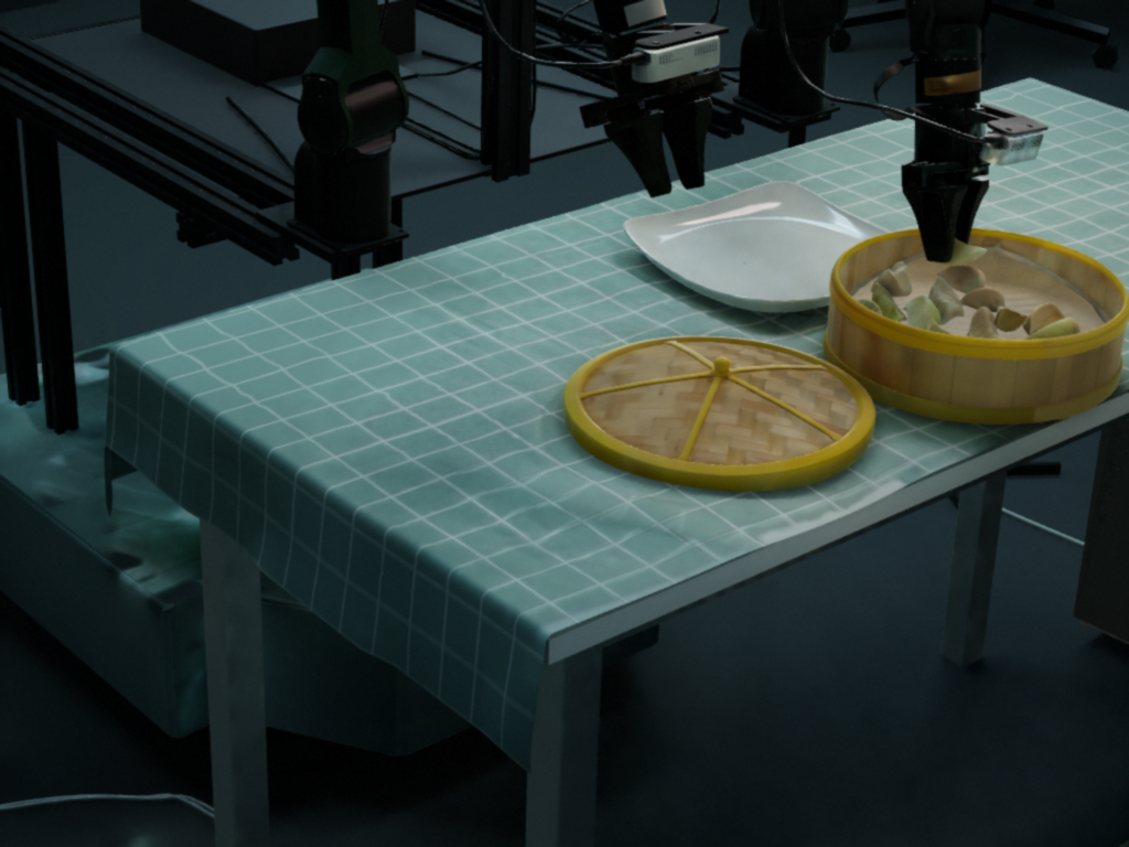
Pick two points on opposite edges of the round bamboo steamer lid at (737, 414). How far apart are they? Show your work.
Physical size ≈ 25.5 cm
Edge pixels: (563, 400), (874, 426)
Size in the image = √((874 − 563)² + (426 − 400)²) = 312 px
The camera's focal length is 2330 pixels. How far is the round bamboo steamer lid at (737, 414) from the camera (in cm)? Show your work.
Depth = focal length × physical size ÷ size in the image = 2330 × 25.5 ÷ 312 = 190.4 cm
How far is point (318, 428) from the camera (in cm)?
190.7
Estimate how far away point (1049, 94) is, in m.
2.70
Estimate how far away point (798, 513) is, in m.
1.81
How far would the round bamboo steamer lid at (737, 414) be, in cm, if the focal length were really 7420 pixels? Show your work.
Depth = focal length × physical size ÷ size in the image = 7420 × 25.5 ÷ 312 = 606.4 cm
